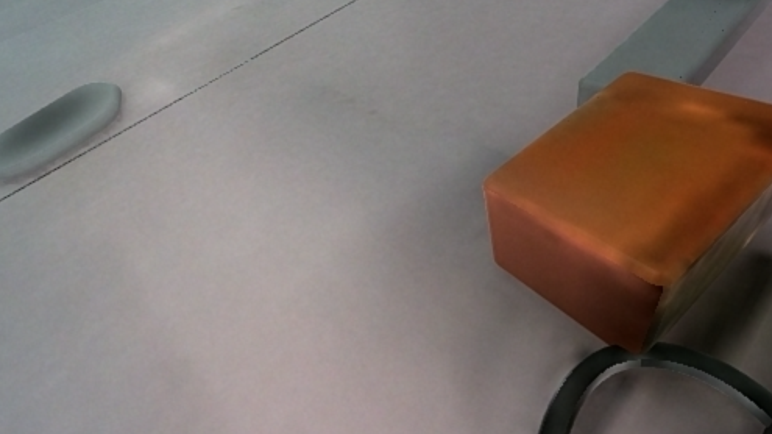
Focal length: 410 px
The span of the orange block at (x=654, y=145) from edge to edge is 14.1cm.
